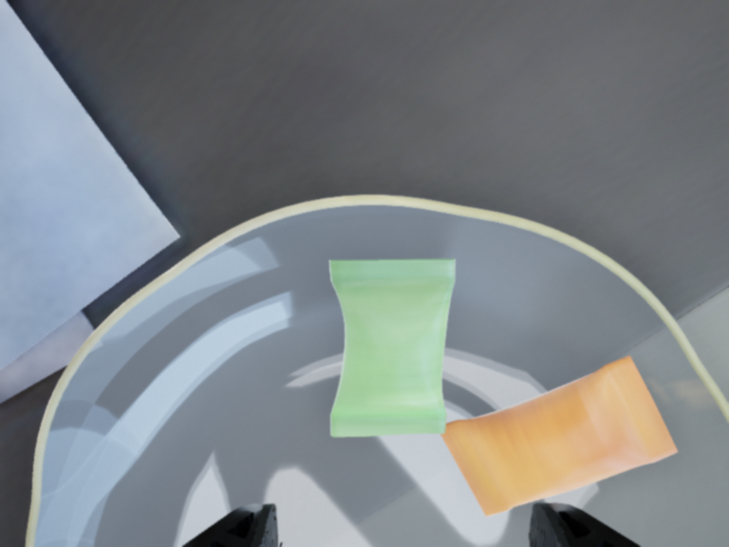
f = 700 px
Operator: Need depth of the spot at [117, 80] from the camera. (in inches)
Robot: 6.2 inches
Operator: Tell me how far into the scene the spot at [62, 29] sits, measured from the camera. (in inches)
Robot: 6.1 inches
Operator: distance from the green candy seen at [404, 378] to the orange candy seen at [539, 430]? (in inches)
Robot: 1.2 inches
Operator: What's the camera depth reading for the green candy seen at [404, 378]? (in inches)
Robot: 5.9 inches
